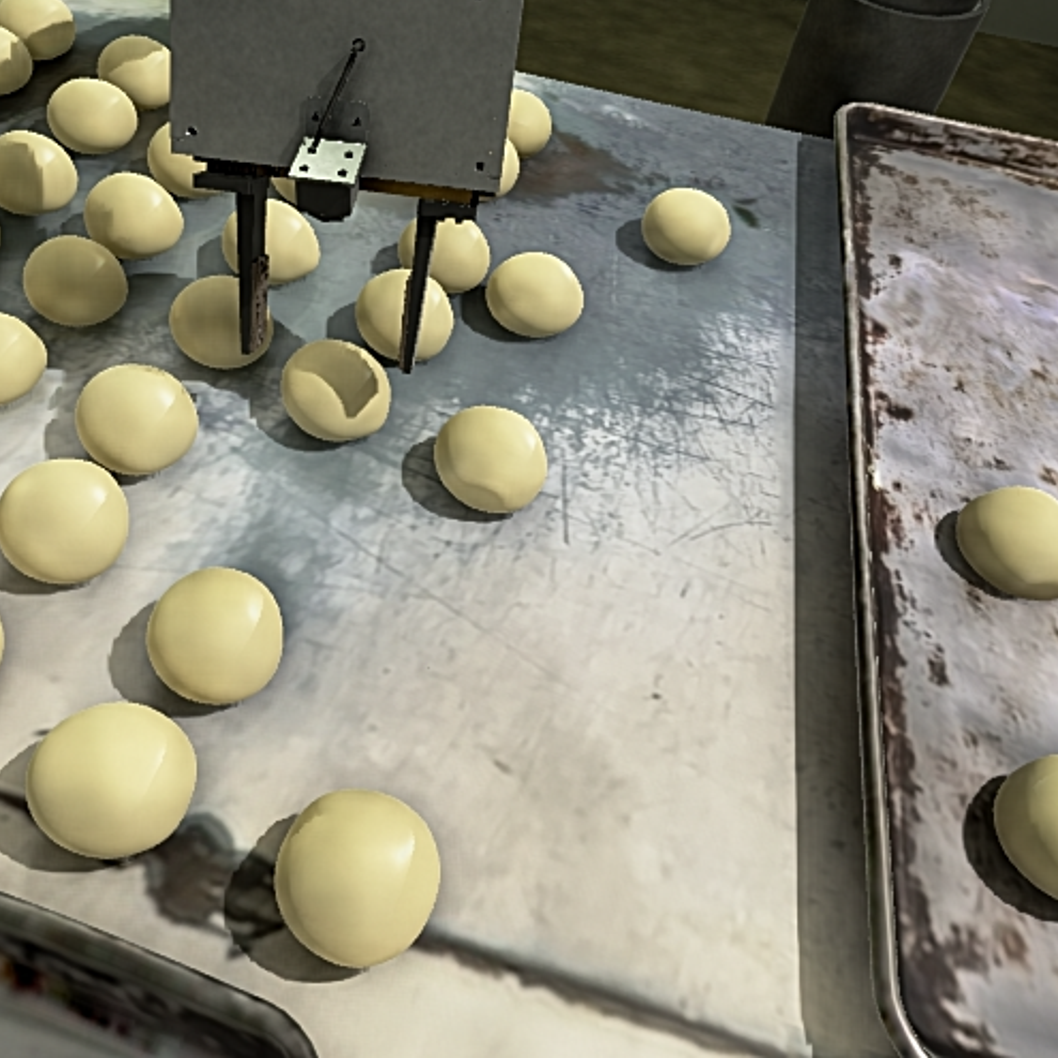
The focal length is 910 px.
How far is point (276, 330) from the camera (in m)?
0.544
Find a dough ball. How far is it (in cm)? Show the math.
Pixel: (223, 657)
Edge pixels: (213, 566), (213, 702)
Size in the image = 702 - 566 = 136 px
True size ≈ 5.8 cm
Depth = focal length * true size / size in the image = 910 * 5.8 / 136 = 38.8 cm
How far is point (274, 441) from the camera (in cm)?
48.9
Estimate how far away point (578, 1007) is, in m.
0.329
